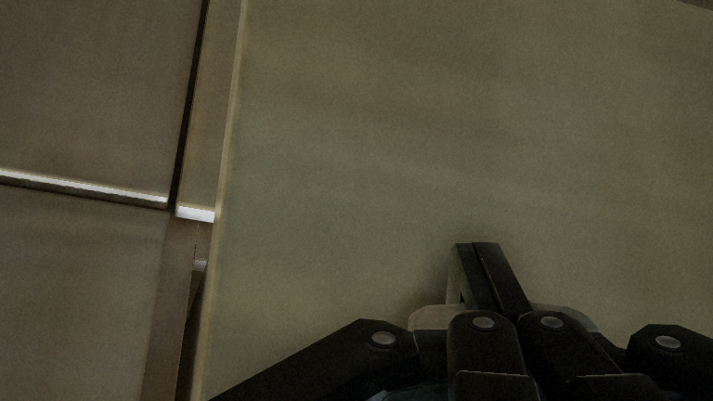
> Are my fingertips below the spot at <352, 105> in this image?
Yes.
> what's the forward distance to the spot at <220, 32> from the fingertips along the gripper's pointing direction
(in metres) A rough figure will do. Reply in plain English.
Only counting the approach direction, the spot at <220, 32> is forward of the fingertip plane by 0.36m.
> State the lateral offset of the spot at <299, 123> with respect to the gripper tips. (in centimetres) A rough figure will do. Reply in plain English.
Lining my fingers up with the spot at <299, 123> takes a sideways move of 4cm left.
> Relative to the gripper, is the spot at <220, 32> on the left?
Yes
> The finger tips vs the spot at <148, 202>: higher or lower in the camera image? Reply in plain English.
In the camera image, the finger tips appear lower than the spot at <148, 202>.
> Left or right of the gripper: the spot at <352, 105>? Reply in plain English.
With respect to the fingers, the spot at <352, 105> is located on the left.
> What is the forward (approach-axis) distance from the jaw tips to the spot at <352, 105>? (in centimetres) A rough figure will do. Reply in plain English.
Looking down the gripper's axis, the fingertips are behind the spot at <352, 105> by 4cm.
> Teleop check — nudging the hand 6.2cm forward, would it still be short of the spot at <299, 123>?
No
